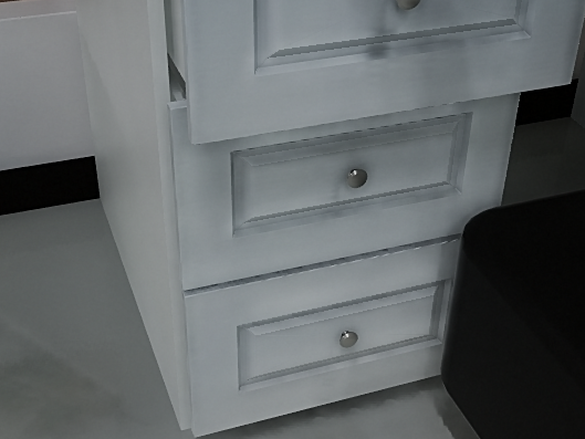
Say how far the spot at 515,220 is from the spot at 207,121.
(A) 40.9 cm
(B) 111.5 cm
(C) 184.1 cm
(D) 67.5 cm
A
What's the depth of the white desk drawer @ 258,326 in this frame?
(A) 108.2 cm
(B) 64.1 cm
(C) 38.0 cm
A
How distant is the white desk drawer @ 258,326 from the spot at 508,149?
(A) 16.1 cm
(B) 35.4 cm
B
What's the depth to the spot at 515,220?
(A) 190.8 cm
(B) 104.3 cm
B
